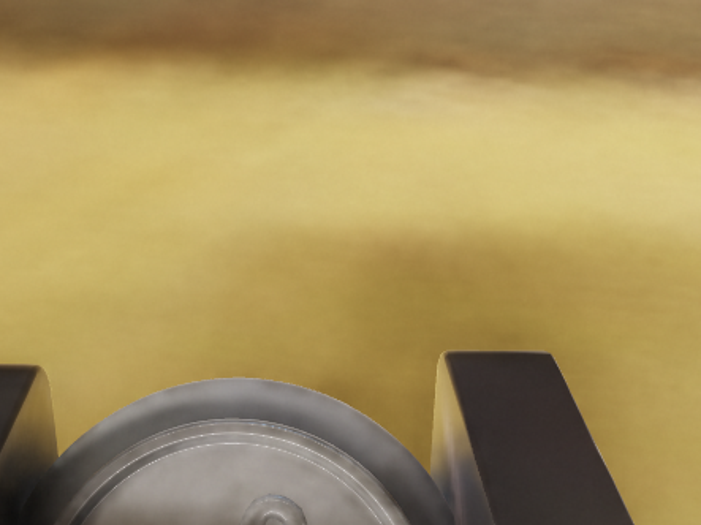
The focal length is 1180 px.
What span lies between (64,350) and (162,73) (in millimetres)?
33

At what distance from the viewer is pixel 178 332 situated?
0.416 ft

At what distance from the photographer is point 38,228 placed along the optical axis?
0.421ft

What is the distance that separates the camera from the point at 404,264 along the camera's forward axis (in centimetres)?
12.9

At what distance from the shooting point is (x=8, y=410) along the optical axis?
6.8 centimetres

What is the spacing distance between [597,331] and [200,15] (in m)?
0.057

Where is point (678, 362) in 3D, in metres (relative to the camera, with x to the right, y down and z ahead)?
(0.035, 0.011, 0.128)

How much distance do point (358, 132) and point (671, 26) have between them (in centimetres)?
3.8

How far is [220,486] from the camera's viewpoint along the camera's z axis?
66 millimetres

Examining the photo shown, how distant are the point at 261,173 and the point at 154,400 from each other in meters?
0.063

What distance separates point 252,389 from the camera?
0.070 metres

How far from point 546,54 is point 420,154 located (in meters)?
0.019

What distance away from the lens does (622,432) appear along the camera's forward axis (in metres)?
0.126

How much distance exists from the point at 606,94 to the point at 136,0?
0.179 ft

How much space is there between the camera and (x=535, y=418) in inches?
2.63

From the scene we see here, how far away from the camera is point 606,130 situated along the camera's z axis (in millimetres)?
133

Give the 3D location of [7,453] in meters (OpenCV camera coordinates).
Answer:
(-0.019, 0.011, 0.066)

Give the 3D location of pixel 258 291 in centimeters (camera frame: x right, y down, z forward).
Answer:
(-1.0, 0.3, 12.8)
